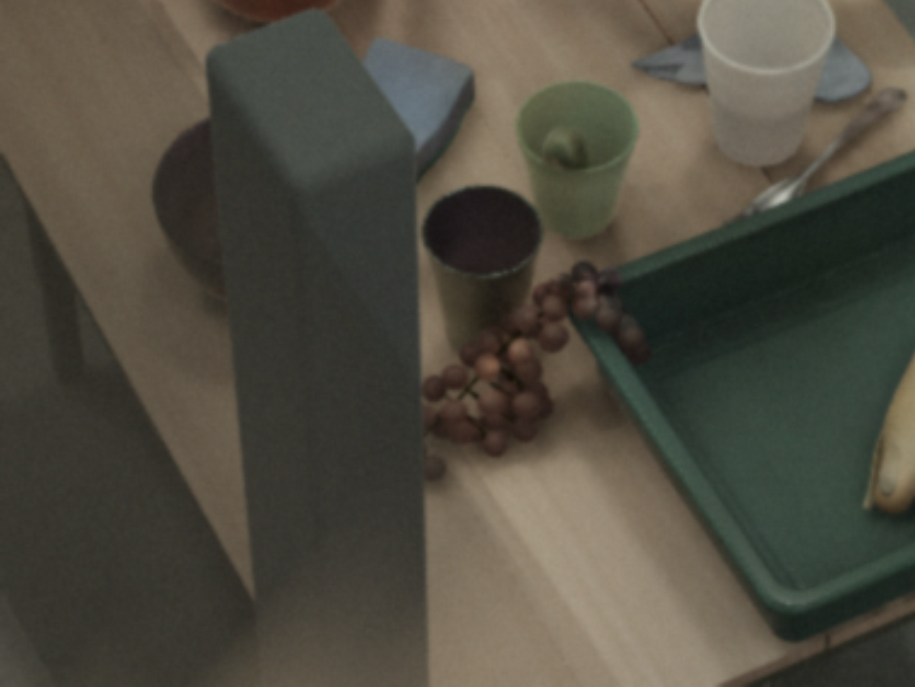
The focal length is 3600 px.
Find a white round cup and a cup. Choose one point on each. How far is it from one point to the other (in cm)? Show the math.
White round cup: at (746, 30), depth ≈ 240.0 cm
Cup: at (468, 221), depth ≈ 227.3 cm
Offset in the image plane ≈ 22.3 cm
Depth offset = 240.0 − 227.3 = 12.7 cm
Distance = √(offset in the image plane² + depth offset²) = √(22.3² + 12.7²) = 25.7 cm
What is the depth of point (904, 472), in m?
2.22
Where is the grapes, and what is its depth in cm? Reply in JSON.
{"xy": [601, 293], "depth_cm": 222.9}
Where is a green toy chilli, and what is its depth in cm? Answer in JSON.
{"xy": [574, 151], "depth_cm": 226.4}
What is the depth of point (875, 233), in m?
2.35
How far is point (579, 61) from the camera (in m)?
2.47
